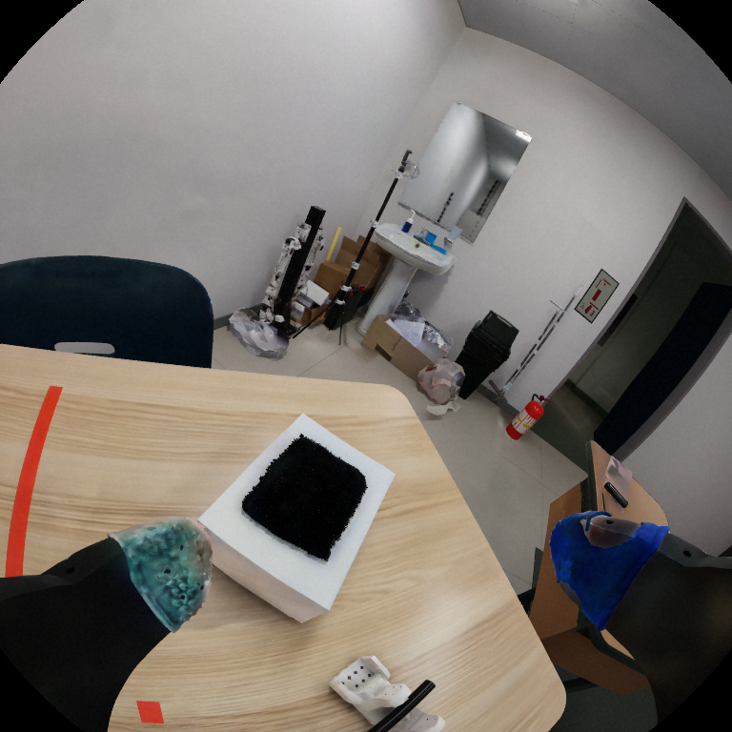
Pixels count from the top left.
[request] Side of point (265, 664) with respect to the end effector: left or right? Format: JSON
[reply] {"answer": "left"}
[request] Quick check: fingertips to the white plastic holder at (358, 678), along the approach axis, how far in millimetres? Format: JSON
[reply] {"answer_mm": 54}
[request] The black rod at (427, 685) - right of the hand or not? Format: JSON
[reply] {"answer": true}
